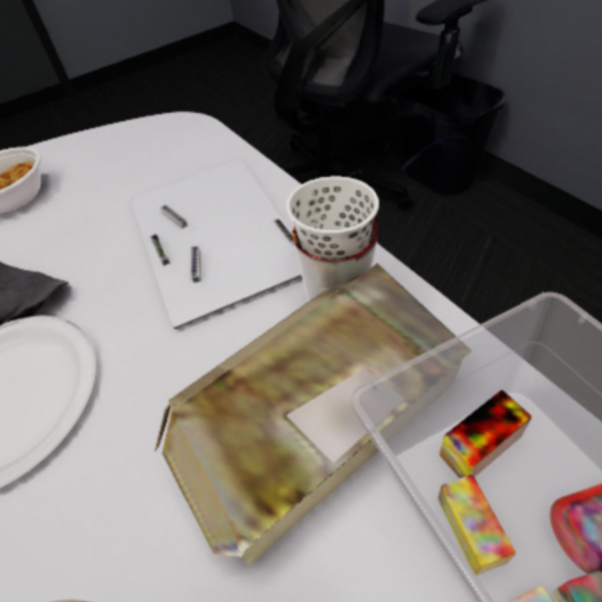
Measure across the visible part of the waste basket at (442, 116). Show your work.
Physical span ≈ 34.6 cm
Edges: (397, 112), (486, 148)
Span in the image = √((486 − 397)² + (148 − 112)²) = 96 px
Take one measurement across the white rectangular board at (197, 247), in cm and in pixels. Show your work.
Physical span ≈ 19.3 cm
Edges: (152, 264), (279, 217)
Span in the image = √((279 − 152)² + (264 − 217)²) = 135 px
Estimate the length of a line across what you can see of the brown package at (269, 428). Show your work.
Physical span ≈ 27.4 cm
Edges: (186, 502), (416, 299)
Span in the image = √((416 − 186)² + (502 − 299)²) = 307 px
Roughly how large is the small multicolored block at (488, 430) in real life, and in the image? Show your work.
Physical span ≈ 7.9 cm
Edges: (448, 465), (519, 404)
Span in the image = √((519 − 448)² + (465 − 404)²) = 94 px
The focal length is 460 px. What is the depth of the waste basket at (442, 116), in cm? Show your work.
Depth = focal length × physical span ÷ span in the image = 460 × 34.6 ÷ 96 = 165.8 cm
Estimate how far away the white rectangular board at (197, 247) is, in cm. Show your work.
Depth = focal length × physical span ÷ span in the image = 460 × 19.3 ÷ 135 = 65.8 cm
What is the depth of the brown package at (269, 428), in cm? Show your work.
Depth = focal length × physical span ÷ span in the image = 460 × 27.4 ÷ 307 = 41.1 cm
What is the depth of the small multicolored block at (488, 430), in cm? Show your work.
Depth = focal length × physical span ÷ span in the image = 460 × 7.9 ÷ 94 = 38.7 cm
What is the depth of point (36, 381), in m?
0.542
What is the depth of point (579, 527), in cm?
31.8
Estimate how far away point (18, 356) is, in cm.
57.3
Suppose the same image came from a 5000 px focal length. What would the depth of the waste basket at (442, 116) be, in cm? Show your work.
Depth = focal length × physical span ÷ span in the image = 5000 × 34.6 ÷ 96 = 1802.1 cm
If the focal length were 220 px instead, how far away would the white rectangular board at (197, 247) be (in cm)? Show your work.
Depth = focal length × physical span ÷ span in the image = 220 × 19.3 ÷ 135 = 31.5 cm
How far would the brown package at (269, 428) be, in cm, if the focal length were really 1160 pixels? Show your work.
Depth = focal length × physical span ÷ span in the image = 1160 × 27.4 ÷ 307 = 103.5 cm
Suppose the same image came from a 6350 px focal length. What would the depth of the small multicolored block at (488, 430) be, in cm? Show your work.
Depth = focal length × physical span ÷ span in the image = 6350 × 7.9 ÷ 94 = 533.7 cm
